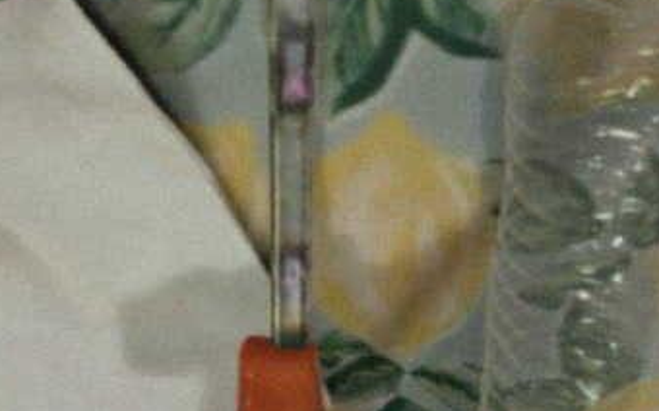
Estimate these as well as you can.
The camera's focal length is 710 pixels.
* **Distance (the white paper napkin near (61, 245), point (173, 175)):** 47 millimeters
* **depth at the clear plastic water bottle near (627, 344):** 177 millimeters
* **Euclidean distance point (233, 241) to the clear plastic water bottle near (627, 344):** 125 millimeters
* **point (152, 322) depth (from camera):** 258 millimeters
* **camera range to the white paper napkin near (61, 245):** 238 millimeters
* **camera-to-point (239, 264) distance:** 244 millimeters
* **point (320, 136) range from camera:** 225 millimeters
* **depth reading for point (264, 126):** 225 millimeters
